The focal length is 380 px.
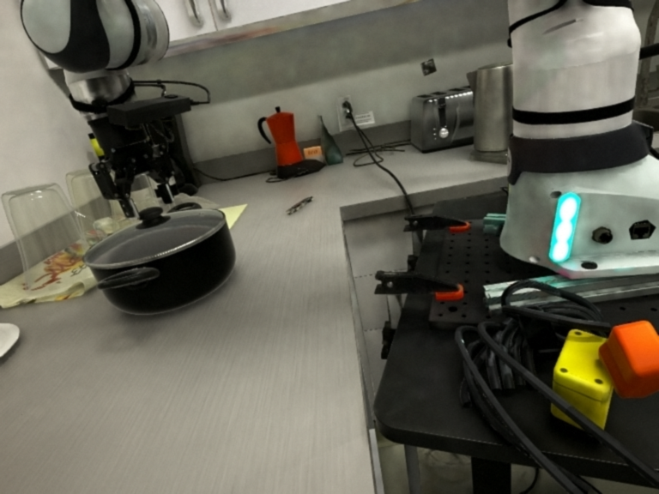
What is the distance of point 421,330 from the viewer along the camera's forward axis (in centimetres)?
43.5

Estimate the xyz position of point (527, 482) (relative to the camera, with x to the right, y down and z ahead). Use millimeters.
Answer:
(604, 719, 1155)

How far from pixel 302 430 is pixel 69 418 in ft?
0.962

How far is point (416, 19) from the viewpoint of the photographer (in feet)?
4.533

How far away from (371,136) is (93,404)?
52.22 inches

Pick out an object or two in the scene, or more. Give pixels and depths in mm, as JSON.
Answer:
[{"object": "black pot", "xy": [214, 257], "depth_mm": 646}, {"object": "clear tapered container", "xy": [31, 210], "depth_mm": 758}]

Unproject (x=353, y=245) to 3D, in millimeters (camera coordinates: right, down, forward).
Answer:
(66, -4, 1058)

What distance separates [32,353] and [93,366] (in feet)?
0.500

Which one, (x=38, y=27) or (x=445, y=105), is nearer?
(x=38, y=27)

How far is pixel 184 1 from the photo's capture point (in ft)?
3.401

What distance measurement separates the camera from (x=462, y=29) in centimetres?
139.8

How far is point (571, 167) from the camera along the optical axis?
0.383 meters

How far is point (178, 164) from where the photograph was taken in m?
1.485

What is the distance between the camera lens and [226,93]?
4.831 feet

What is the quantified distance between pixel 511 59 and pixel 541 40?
1.279m

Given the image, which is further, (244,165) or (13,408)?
(244,165)

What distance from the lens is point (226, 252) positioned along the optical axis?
67.8 cm

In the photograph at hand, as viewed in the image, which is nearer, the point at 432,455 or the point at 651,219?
the point at 651,219
